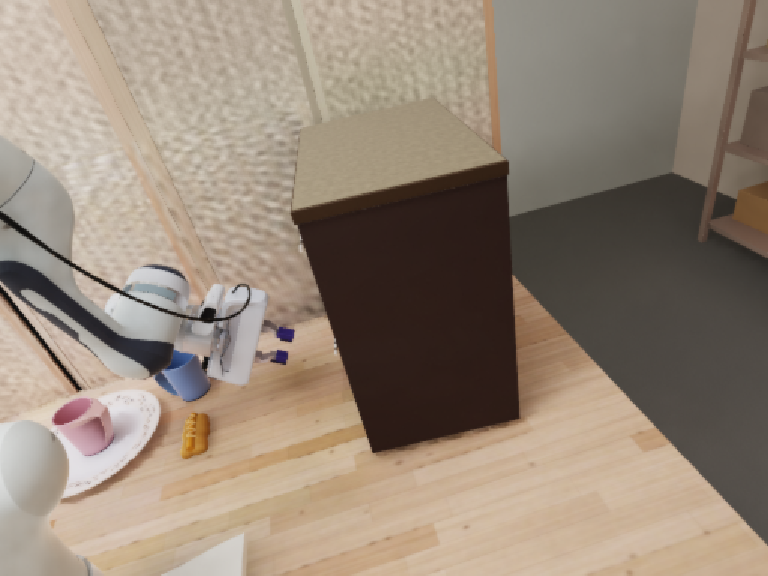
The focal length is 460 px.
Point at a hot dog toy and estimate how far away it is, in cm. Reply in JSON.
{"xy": [192, 443], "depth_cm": 89.2}
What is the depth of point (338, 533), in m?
0.711
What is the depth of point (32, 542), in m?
0.451
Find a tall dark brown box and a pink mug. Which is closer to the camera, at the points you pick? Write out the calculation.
Tall dark brown box: at (426, 225), depth ≈ 58.5 cm
Pink mug: at (86, 417), depth ≈ 89.5 cm
Compare the depths: 58.5 < 89.5
Closer: tall dark brown box
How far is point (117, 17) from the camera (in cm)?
79.1
